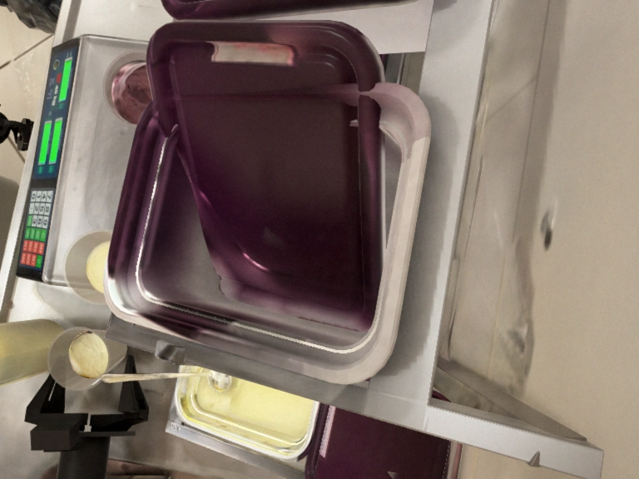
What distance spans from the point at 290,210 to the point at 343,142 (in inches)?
2.16

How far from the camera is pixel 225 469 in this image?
0.764m

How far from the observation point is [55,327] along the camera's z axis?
74.9cm

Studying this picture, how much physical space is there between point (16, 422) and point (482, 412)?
2.478ft

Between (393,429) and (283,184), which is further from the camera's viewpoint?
(393,429)

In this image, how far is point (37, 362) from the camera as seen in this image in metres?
0.682

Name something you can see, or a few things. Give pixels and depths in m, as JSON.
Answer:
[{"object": "metal spoon", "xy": [220, 382], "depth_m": 0.565}, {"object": "container", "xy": [250, 184], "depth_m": 0.298}]

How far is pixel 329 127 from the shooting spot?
0.257 m

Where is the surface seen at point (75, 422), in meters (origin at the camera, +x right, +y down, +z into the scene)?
(-0.275, 0.207, 0.602)

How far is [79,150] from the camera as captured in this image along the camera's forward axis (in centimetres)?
67.8

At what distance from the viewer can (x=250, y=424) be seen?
1.780 ft

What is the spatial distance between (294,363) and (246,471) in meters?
0.610

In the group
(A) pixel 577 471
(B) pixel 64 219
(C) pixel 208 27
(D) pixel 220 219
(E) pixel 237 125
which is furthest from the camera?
(B) pixel 64 219

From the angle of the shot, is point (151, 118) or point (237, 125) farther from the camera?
point (151, 118)

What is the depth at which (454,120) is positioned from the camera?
239mm

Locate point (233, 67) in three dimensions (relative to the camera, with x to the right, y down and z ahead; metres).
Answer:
(-0.043, -0.086, 0.267)

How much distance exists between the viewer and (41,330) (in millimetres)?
707

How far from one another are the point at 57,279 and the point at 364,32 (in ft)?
1.721
